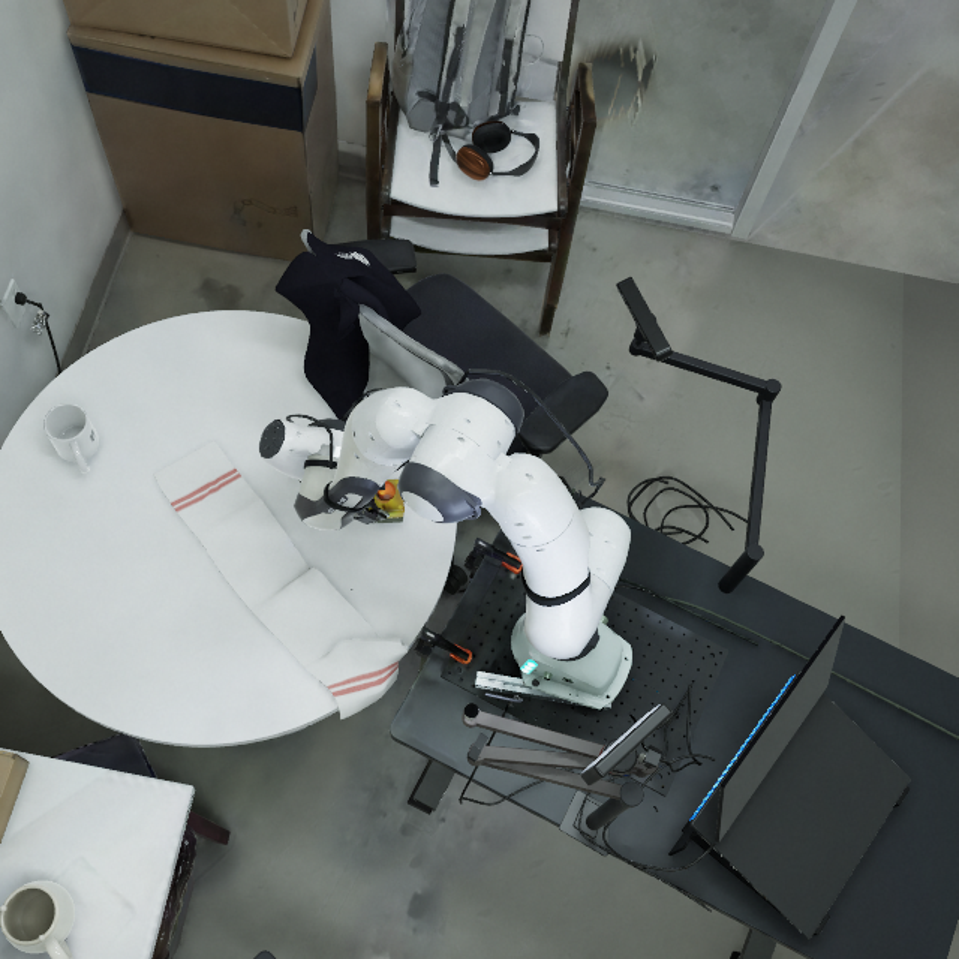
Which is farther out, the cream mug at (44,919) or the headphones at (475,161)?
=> The headphones
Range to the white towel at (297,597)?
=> 6.8 feet
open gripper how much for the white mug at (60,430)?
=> 0.3 feet
